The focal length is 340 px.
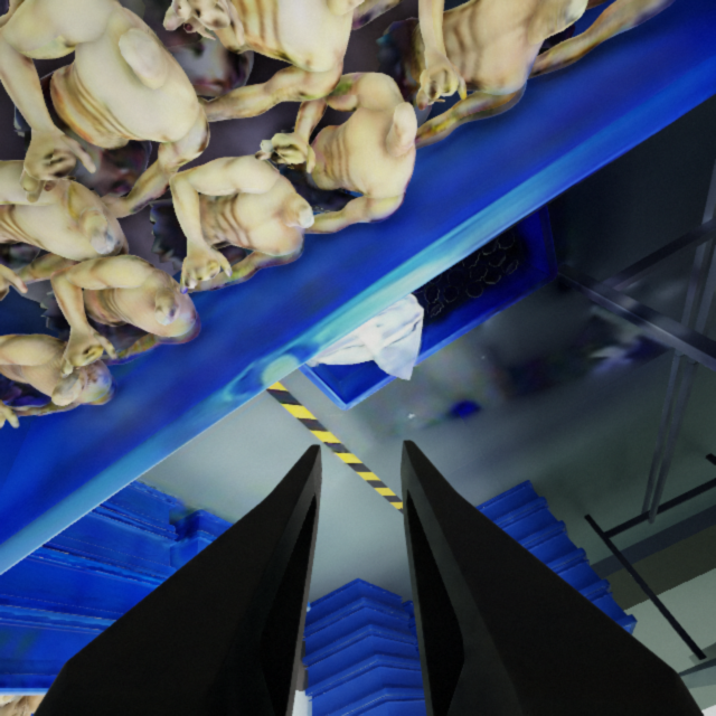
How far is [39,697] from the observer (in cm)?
75.6

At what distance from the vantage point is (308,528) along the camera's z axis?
0.097 metres

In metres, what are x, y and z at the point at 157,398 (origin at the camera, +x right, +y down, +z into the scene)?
(-0.141, 0.029, 0.240)

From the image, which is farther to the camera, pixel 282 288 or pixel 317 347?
pixel 282 288

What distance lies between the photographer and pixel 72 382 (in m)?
0.223

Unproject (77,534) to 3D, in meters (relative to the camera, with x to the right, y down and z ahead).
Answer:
(-0.686, 0.431, 0.833)

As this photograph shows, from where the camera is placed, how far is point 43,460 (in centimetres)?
27.3

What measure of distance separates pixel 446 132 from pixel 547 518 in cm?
188.8

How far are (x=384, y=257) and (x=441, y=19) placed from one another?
12.5 centimetres

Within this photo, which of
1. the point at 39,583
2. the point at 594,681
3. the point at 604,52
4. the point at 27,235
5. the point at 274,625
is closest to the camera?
the point at 594,681

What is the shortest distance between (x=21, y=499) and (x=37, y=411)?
7.0 centimetres

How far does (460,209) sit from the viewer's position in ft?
0.650

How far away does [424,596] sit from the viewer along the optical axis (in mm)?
84

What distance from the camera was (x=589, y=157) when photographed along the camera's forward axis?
0.603 feet

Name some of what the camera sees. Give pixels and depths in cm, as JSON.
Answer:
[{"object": "blue crate", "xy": [529, 281], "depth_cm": 86.4}]

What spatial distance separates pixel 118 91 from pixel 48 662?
3.234 feet

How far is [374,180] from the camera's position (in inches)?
7.96
